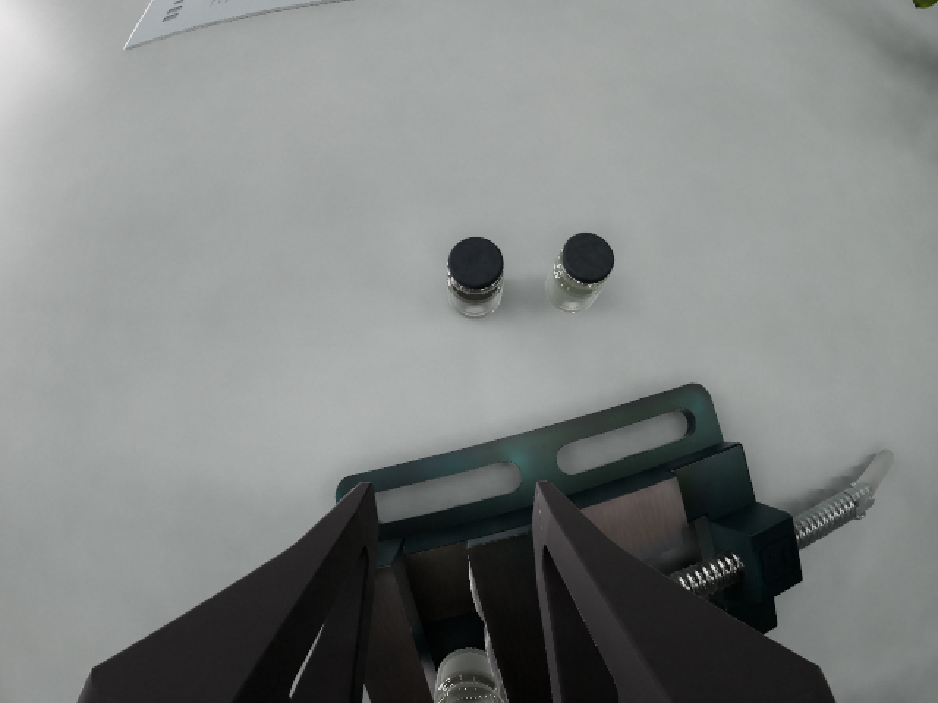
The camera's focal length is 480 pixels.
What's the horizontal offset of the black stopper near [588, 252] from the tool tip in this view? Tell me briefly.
Maybe 47 mm right.
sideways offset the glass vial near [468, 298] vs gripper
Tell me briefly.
About 5 mm right.
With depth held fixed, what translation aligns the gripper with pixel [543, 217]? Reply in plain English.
38 mm right and 43 mm up in the end effector's frame.
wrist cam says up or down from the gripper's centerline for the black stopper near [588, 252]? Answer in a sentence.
That's a move up.
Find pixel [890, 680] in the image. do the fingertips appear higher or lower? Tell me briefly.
The fingertips are higher in the image.
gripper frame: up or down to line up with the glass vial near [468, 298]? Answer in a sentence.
In the tool frame, pointing straight at the glass vial near [468, 298] requires the gripper to move up.
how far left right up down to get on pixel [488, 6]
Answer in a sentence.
Correction is 20 mm right and 161 mm up.
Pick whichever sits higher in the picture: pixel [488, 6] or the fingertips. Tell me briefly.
In the picture, pixel [488, 6] appears higher than the fingertips.
